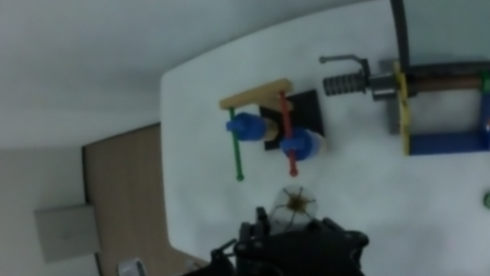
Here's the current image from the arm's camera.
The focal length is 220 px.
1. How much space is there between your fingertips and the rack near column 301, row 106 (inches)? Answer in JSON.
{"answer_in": 11.0}
